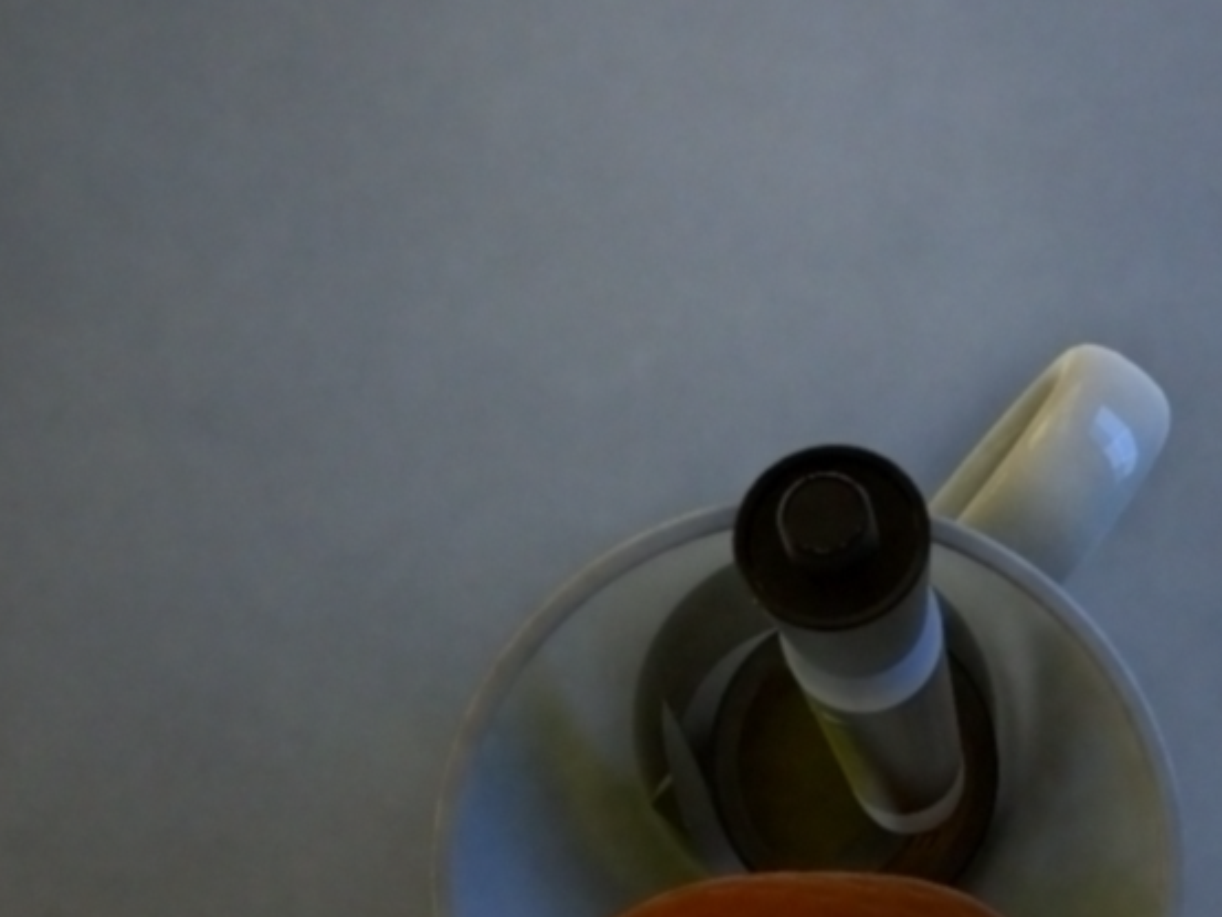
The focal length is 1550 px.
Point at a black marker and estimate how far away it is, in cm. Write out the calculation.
Position in the image: (860, 723)
Edges: (829, 741), (953, 698)
Span in the image = √((953 - 829)² + (741 - 698)²) = 131 px
Actual span ≈ 1.6 cm
Distance from the camera = focal length · actual span / span in the image = 1550 · 1.6 / 131 = 18.9 cm
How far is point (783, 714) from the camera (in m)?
0.253
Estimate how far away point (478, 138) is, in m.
0.274
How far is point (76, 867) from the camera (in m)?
0.275
